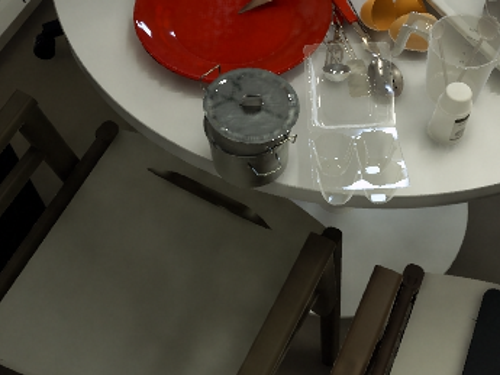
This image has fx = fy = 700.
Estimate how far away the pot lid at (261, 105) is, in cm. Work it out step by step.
Actual size ≈ 10.1 cm
Edge pixels: (203, 105), (299, 105)
Size in pixels = 299 - 203 = 96 px
Distance = focal length * actual size / size in pixels = 700 * 10.1 / 96 = 73.6 cm
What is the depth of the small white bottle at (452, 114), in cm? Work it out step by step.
Actual size ≈ 3.8 cm
Edge pixels: (435, 109), (467, 118)
Size in pixels = sqrt((467 - 435)^2 + (118 - 109)^2) = 33 px
Distance = focal length * actual size / size in pixels = 700 * 3.8 / 33 = 80.6 cm
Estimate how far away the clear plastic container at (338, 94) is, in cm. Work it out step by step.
Actual size ≈ 10.1 cm
Edge pixels: (307, 127), (395, 118)
Size in pixels = sqrt((395 - 307)^2 + (127 - 118)^2) = 88 px
Distance = focal length * actual size / size in pixels = 700 * 10.1 / 88 = 80.3 cm
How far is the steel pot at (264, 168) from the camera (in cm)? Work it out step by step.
Actual size ≈ 8.9 cm
Edge pixels: (210, 148), (284, 169)
Size in pixels = sqrt((284 - 210)^2 + (169 - 148)^2) = 77 px
Distance = focal length * actual size / size in pixels = 700 * 8.9 / 77 = 80.9 cm
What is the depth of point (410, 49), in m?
0.900
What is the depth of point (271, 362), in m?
0.850
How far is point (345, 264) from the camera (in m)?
1.550
